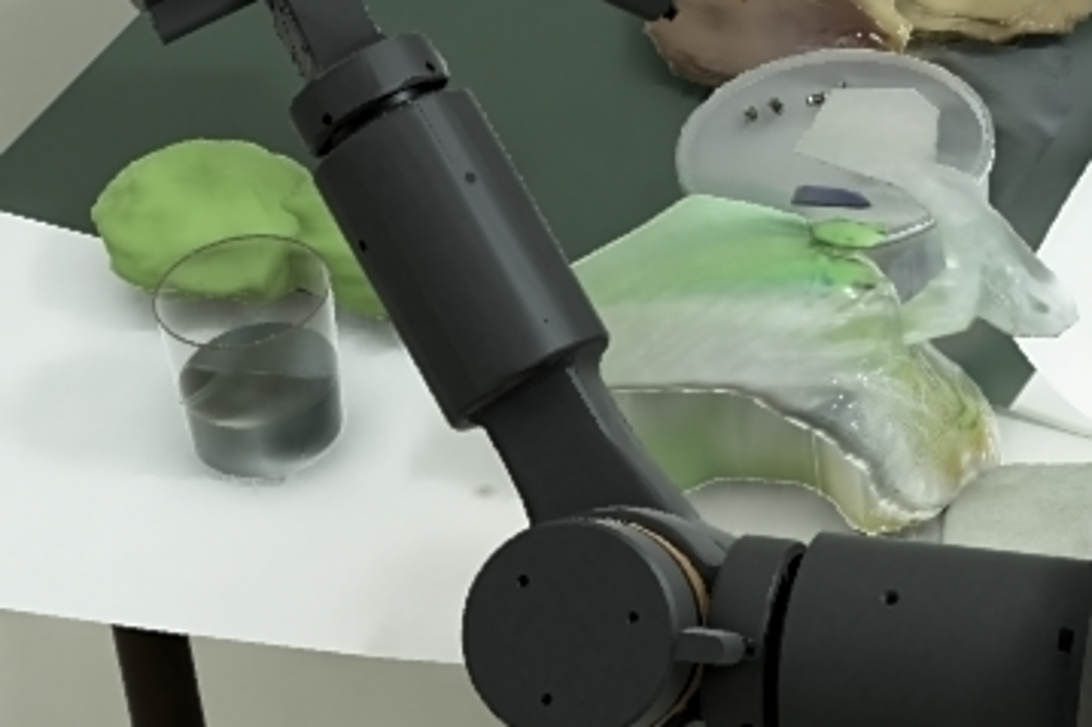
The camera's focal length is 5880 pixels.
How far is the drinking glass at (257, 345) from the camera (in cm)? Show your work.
Actual size ≈ 11.8 cm
Edge pixels: (226, 237), (293, 471)
Size in pixels = √((293 - 226)² + (471 - 237)²) = 243 px
Depth = focal length × actual size / size in pixels = 5880 × 11.8 / 243 = 285.5 cm
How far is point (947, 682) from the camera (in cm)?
217.0
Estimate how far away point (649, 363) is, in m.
2.733
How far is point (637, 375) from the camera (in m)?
2.730
